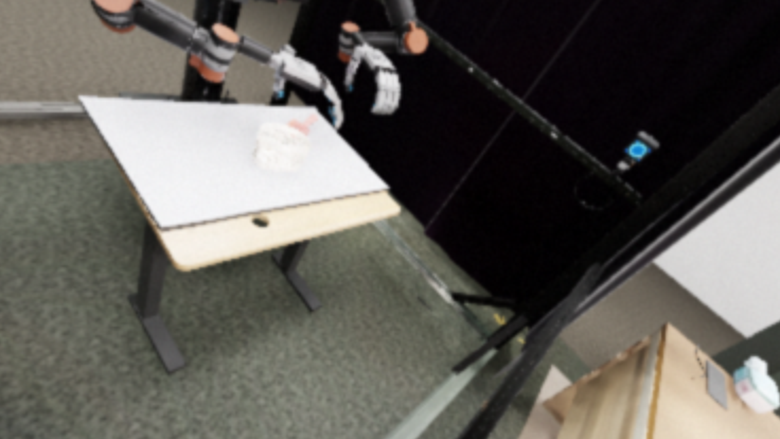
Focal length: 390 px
- What is the width of the white plastic basket?
(1) 15.0 centimetres
(2) 7.8 centimetres
(3) 4.1 centimetres
(4) 2.2 centimetres
- (1) 15.0 centimetres
- Find the distance between the white plastic basket and the camera.
(1) 119.5 centimetres
(2) 167.4 centimetres
- (1) 119.5 centimetres
